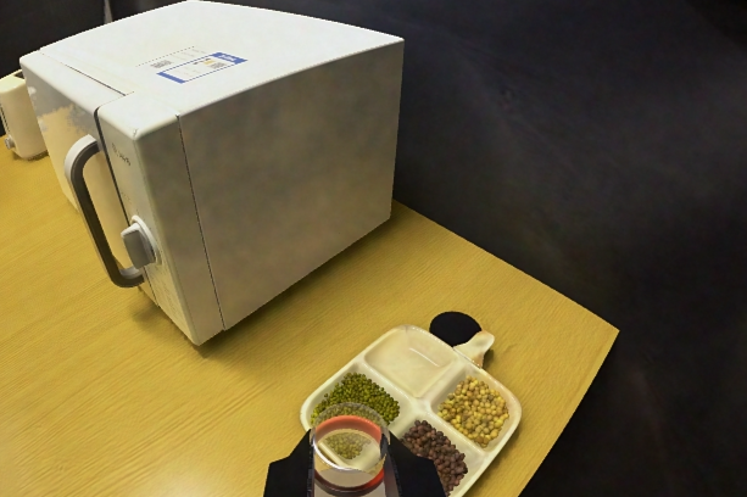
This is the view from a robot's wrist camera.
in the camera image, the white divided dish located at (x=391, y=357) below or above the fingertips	above
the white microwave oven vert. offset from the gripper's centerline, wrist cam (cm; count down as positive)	-12.1
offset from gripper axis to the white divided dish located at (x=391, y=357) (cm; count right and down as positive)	+5.7, +8.4
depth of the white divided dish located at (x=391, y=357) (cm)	46.0
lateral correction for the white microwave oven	left
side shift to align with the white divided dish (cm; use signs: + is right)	+5.7
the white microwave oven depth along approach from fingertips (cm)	22.8
